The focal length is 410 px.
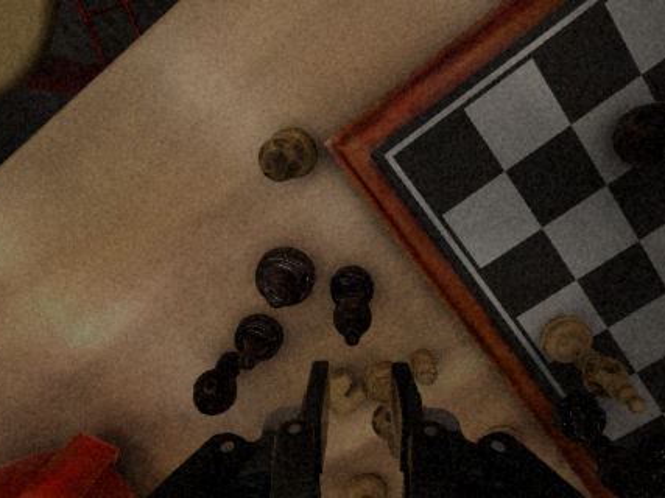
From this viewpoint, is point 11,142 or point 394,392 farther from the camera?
point 11,142

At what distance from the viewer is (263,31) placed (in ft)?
0.72

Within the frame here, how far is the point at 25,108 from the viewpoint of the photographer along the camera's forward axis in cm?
120.1

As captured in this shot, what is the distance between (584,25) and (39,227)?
1.046ft

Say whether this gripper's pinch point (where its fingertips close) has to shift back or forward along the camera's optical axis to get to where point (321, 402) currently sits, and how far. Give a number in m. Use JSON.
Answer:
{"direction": "back", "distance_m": 0.029}

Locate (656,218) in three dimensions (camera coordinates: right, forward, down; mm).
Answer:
(180, 222, -17)

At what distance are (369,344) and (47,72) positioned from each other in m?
0.59

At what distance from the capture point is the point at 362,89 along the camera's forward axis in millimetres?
227

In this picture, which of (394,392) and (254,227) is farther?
(254,227)

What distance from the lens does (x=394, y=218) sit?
0.756 ft

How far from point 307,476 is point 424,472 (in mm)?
31

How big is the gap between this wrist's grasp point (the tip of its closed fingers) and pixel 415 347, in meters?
0.11

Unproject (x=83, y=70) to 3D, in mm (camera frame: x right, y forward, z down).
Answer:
(-375, 644, -269)

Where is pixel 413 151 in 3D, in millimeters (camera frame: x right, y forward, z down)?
(43, 216, -51)

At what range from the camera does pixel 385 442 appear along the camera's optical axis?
0.30 meters

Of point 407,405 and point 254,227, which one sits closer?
point 407,405

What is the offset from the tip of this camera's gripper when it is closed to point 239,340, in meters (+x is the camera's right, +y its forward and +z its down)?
(-0.069, 0.094, 0.003)

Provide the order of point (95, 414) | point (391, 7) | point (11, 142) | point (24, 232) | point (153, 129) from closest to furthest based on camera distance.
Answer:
point (391, 7) < point (153, 129) < point (24, 232) < point (95, 414) < point (11, 142)

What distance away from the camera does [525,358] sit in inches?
9.87

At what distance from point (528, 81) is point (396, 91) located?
66mm

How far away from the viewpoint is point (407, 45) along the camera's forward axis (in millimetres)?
219

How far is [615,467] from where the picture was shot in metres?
0.21

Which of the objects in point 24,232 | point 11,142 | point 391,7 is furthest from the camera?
point 11,142

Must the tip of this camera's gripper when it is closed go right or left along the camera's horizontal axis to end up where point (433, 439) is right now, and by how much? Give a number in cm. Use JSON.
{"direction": "right", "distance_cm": 1.8}

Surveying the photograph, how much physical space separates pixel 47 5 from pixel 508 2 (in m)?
0.55

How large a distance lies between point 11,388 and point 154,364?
0.332 feet

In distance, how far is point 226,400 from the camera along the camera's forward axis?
242mm
